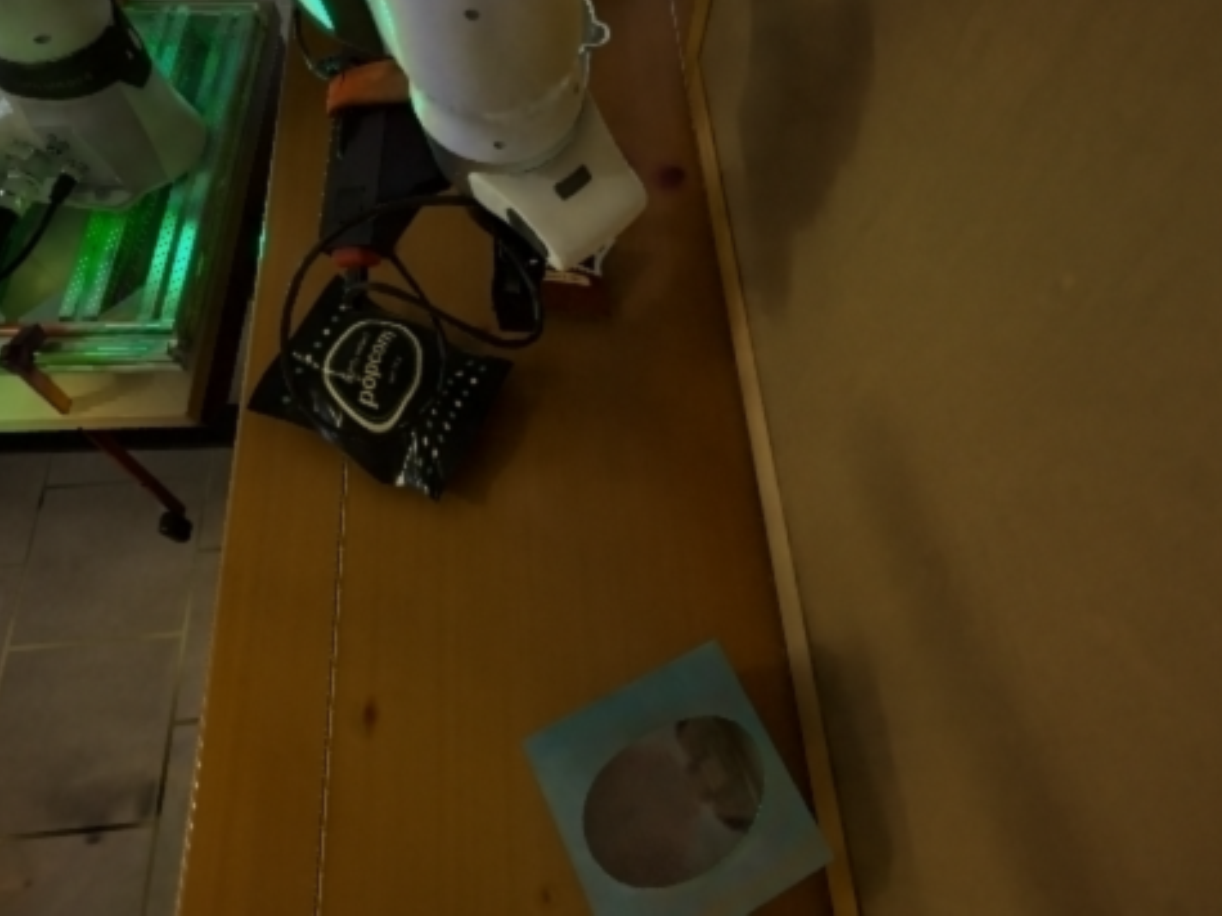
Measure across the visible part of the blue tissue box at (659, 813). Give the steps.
Real size ~ 10.9 cm
Edges: (571, 860), (776, 752)
Apparent size = sqrt((776 - 571)**2 + (860 - 752)**2) = 232 px
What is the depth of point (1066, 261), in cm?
24.0
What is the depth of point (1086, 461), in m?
0.23
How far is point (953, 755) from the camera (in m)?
0.32
